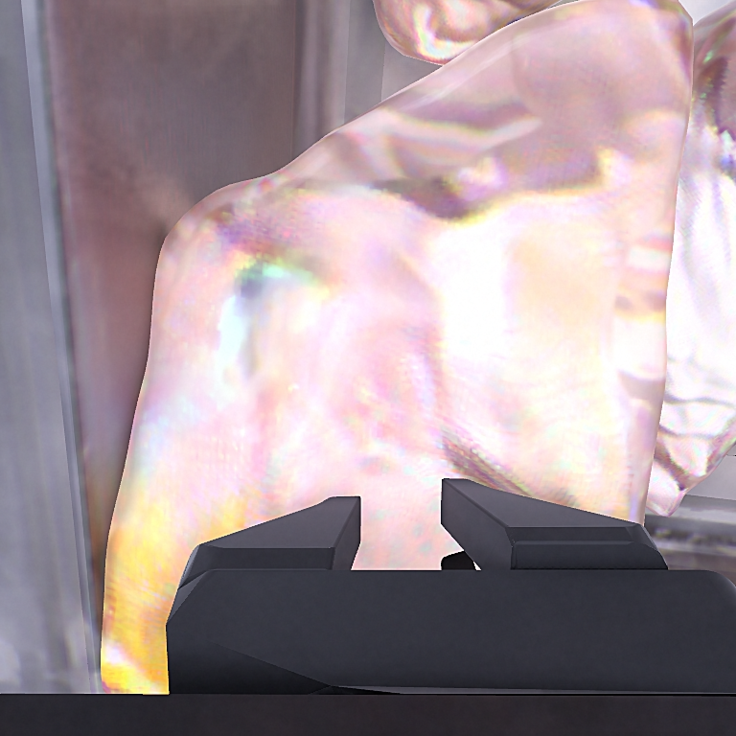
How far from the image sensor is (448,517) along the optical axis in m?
0.154

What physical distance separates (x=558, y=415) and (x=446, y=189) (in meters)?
0.046

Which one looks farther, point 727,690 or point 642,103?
point 642,103

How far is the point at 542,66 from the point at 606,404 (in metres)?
0.061

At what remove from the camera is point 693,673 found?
84 mm

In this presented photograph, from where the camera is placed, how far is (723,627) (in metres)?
0.090

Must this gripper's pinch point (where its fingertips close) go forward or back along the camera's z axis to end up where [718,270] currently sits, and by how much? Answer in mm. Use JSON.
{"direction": "forward", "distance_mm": 72}

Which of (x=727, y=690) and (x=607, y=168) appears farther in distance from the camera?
(x=607, y=168)

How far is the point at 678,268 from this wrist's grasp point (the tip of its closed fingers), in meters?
0.131

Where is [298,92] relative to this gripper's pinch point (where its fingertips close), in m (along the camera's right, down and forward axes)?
(-0.031, -0.127, 0.101)

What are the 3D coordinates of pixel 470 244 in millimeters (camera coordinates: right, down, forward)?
(19, -23, 152)

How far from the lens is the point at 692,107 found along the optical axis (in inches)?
9.47

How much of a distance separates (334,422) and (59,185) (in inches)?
2.42

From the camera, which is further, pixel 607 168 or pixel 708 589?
pixel 607 168

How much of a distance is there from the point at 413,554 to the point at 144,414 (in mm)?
61

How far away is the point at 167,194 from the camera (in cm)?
16.7

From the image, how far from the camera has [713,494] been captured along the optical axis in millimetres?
343

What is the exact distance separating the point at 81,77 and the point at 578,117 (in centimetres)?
8.3

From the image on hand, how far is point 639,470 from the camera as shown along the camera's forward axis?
0.488 feet

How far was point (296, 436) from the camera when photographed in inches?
5.88

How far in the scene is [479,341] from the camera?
0.490 ft

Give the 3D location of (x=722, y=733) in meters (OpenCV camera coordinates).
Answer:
(0.033, 0.034, 0.075)

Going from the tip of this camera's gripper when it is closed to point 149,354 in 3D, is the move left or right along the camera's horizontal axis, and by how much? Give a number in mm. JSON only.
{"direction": "left", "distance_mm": 52}

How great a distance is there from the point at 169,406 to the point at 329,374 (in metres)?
0.036

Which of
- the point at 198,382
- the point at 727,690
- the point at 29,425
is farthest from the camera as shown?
the point at 198,382

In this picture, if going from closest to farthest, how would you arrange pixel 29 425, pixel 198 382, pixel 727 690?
pixel 727 690 < pixel 29 425 < pixel 198 382

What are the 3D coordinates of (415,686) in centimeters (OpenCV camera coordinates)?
(0.5, 3.4, 8.7)
